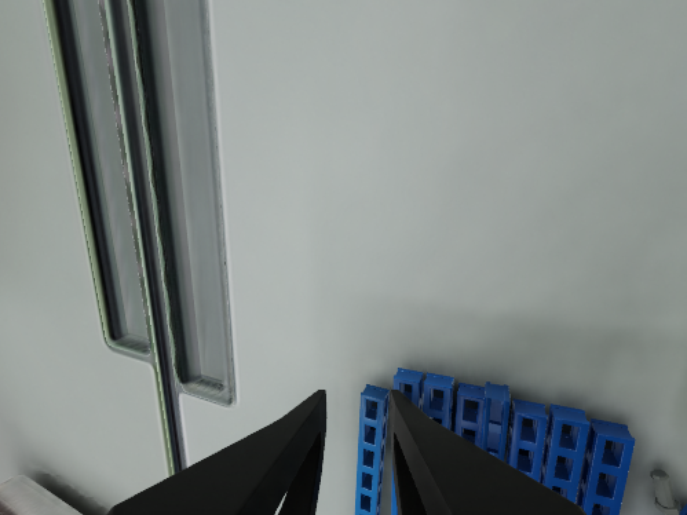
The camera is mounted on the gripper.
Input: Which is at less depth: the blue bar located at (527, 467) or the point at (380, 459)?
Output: the blue bar located at (527, 467)
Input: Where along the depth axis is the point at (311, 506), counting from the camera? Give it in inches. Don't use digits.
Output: three inches
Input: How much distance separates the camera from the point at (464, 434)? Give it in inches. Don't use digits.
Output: five inches
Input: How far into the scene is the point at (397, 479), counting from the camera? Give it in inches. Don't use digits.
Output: four inches
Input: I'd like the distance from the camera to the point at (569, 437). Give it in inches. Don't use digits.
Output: four inches
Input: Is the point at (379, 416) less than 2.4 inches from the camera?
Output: no
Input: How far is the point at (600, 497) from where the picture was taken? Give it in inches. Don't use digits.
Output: four inches
